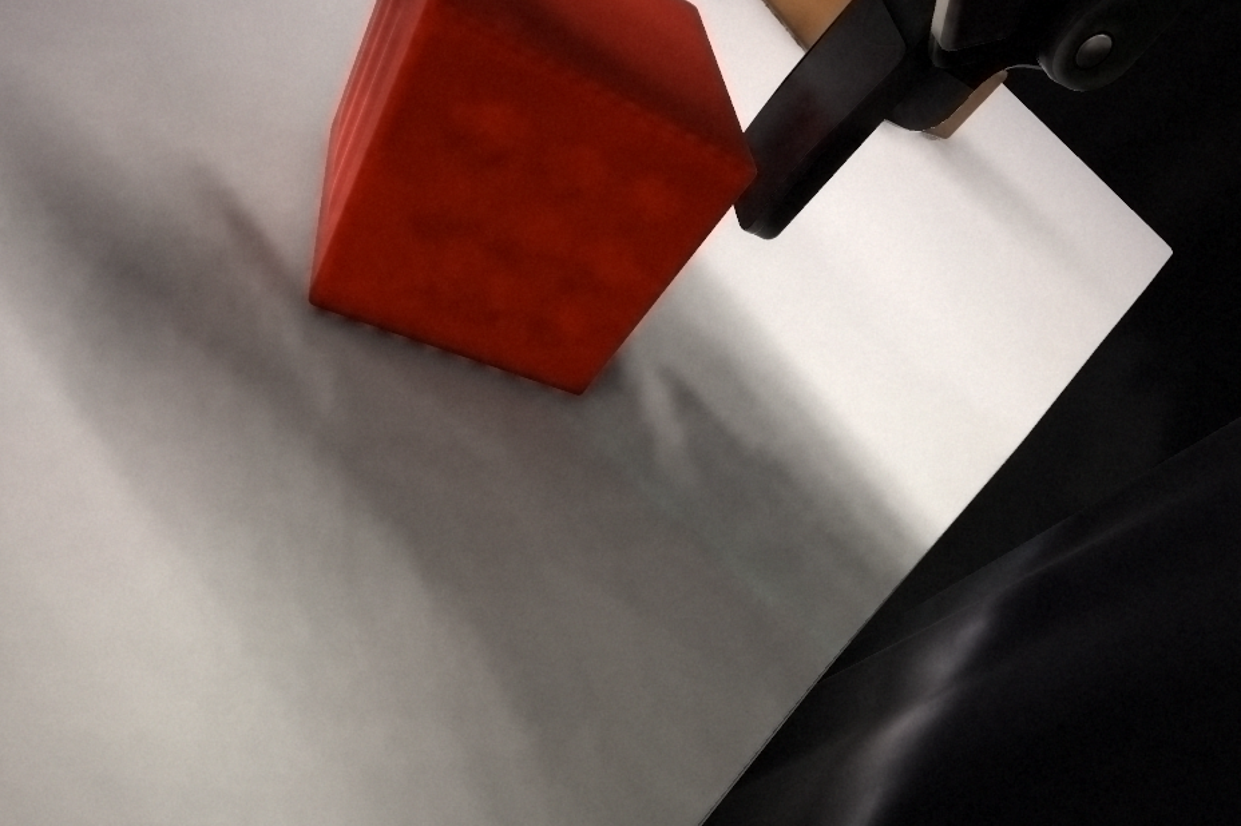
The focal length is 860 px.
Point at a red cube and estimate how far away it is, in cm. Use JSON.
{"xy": [605, 157], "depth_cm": 12.6}
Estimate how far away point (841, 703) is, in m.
0.320
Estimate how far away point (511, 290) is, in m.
0.145
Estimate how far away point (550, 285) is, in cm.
14.4
